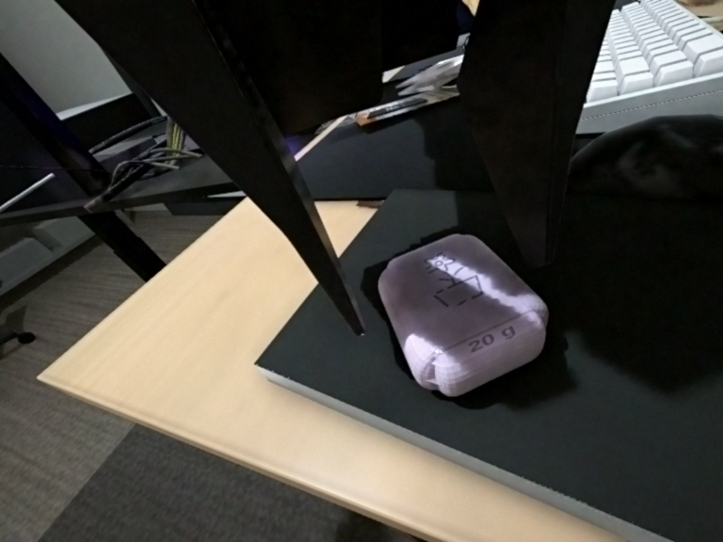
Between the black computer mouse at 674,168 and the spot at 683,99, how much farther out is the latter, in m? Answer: My estimate is 0.043 m.
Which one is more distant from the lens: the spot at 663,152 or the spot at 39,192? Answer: The spot at 39,192 lies farther out.
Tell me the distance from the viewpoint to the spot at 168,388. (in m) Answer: The spot at 168,388 sits about 0.158 m away.
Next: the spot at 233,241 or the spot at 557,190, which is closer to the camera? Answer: Going with the spot at 557,190.
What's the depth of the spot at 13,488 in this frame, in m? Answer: It's about 1.077 m away.
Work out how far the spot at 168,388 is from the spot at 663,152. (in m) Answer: 0.262 m or so.
